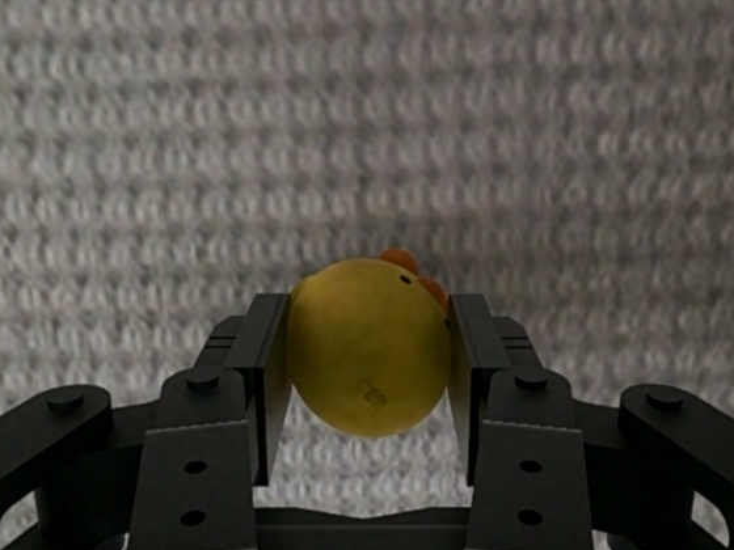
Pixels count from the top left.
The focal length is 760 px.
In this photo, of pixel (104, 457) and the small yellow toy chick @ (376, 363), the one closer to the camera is pixel (104, 457).
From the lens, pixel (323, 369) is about 0.143 meters away.
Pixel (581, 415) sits 0.116 meters from the camera.
